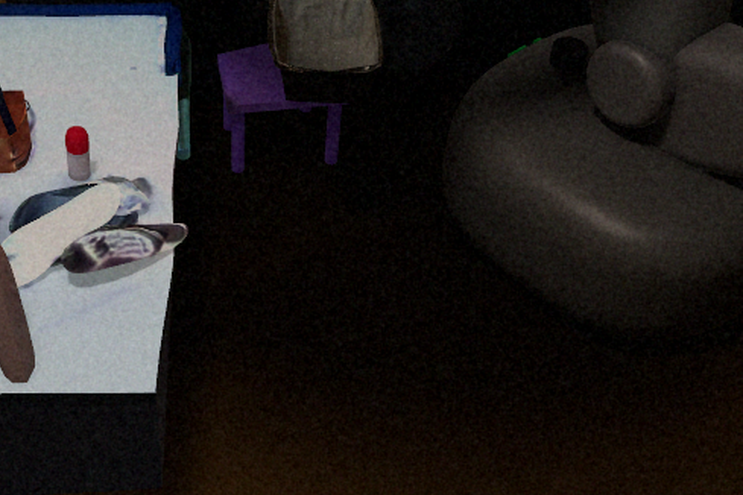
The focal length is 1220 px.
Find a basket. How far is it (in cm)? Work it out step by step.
Pixel: (330, 40)
Opposite edges: (267, 40), (380, 40)
Size in pixels = 380 - 267 = 113 px
Physical size ≈ 19.4 cm
Distance = focal length · physical size / size in pixels = 1220 · 19.4 / 113 = 209.5 cm
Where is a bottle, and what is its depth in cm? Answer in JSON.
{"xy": [81, 172], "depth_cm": 178.6}
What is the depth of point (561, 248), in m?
1.841
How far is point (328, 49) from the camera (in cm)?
220.5
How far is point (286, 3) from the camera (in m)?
2.189
